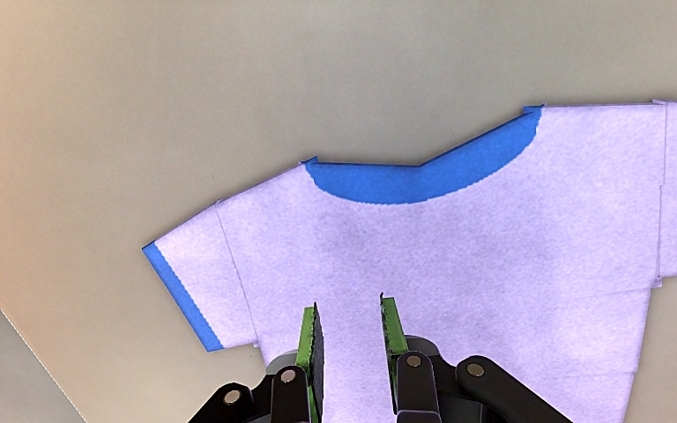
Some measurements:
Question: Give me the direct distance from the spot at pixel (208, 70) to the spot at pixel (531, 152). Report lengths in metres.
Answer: 0.21

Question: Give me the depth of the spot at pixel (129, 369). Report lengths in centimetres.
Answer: 28

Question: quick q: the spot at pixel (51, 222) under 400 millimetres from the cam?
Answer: Yes.

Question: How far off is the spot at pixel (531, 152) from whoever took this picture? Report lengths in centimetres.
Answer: 20

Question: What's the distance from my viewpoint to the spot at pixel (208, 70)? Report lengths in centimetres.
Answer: 20

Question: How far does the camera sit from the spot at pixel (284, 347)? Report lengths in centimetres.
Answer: 26

